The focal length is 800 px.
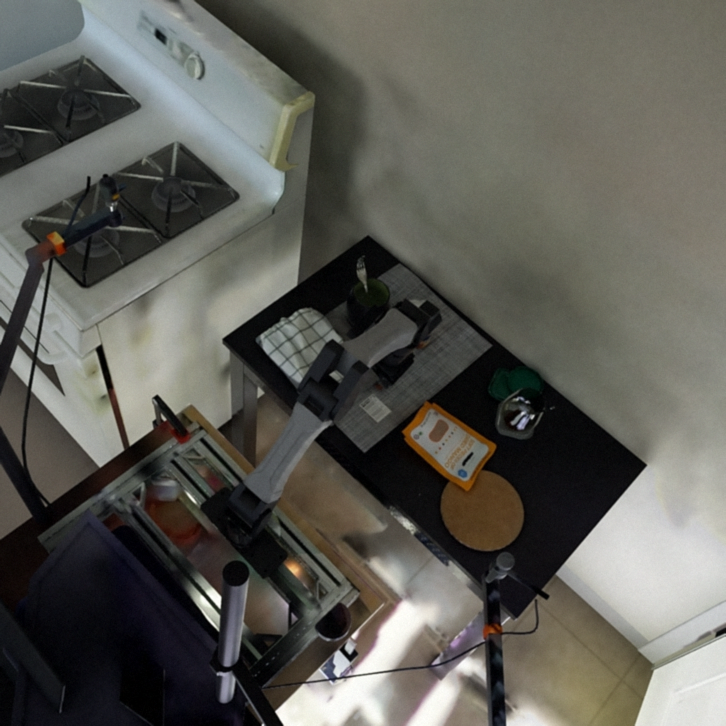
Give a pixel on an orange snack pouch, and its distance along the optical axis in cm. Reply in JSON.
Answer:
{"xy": [454, 456], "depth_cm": 175.5}

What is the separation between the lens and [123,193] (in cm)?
186.7

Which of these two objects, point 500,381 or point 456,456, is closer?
point 456,456

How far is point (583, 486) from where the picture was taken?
5.832 ft

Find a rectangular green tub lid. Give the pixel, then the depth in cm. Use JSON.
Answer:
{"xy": [500, 389], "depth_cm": 188.1}

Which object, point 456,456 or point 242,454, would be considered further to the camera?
point 242,454

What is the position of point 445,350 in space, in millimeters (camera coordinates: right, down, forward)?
(199, -30, 1923)

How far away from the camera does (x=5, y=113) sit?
195.5 cm

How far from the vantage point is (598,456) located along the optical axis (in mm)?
1823

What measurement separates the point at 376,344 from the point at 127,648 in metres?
0.672

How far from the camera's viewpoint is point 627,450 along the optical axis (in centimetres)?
184.1

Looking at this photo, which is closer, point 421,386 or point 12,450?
point 12,450

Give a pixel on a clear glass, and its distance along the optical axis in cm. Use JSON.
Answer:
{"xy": [510, 414], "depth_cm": 174.8}

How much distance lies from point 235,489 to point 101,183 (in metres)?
0.599

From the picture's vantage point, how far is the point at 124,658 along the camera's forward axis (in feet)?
4.335

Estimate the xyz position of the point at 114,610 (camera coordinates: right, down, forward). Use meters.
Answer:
(-0.433, 0.432, 1.388)

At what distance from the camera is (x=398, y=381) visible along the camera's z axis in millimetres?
1860

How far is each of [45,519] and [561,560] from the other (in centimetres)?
105.7

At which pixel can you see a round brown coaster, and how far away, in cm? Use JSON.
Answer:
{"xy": [496, 505], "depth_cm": 171.4}

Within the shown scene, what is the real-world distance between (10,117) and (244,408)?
91.8 centimetres

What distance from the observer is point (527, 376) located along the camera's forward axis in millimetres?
1902
